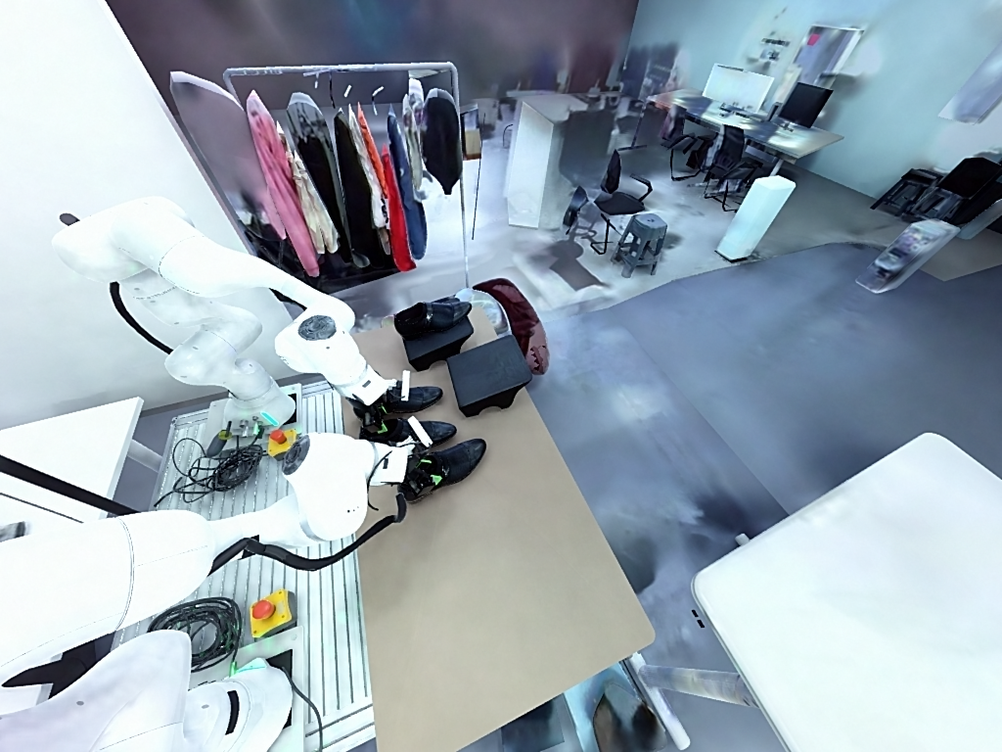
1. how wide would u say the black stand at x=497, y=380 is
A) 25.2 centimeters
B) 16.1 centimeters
A)
